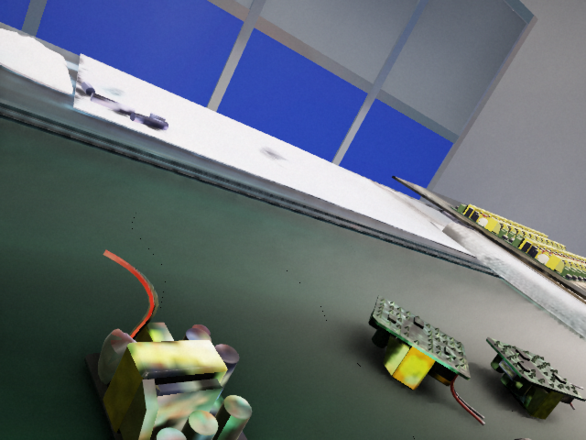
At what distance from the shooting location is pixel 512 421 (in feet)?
0.74

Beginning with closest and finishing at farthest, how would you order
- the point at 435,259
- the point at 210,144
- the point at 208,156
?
the point at 208,156 → the point at 210,144 → the point at 435,259

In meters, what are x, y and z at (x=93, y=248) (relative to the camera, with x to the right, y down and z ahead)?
(-0.080, 0.012, 0.183)

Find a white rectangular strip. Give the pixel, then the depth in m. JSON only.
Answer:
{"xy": [400, 212], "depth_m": 0.631}

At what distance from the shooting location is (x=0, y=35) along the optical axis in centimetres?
37.2

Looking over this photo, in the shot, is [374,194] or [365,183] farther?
[365,183]

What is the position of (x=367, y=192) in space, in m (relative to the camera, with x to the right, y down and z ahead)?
(0.107, -0.040, 0.652)

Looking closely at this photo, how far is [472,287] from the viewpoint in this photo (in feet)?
1.47

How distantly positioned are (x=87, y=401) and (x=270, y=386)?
62 mm

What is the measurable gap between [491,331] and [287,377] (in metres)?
0.23

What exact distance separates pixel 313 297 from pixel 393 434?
3.47 inches

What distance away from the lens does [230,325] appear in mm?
181

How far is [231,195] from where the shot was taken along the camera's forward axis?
13.23 inches

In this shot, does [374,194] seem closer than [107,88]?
No

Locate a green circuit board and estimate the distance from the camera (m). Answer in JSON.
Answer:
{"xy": [529, 378], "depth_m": 0.229}

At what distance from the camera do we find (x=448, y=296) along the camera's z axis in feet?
1.23

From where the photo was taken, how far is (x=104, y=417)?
11.2cm

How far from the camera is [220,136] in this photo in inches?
19.58

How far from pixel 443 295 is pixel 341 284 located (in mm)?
130
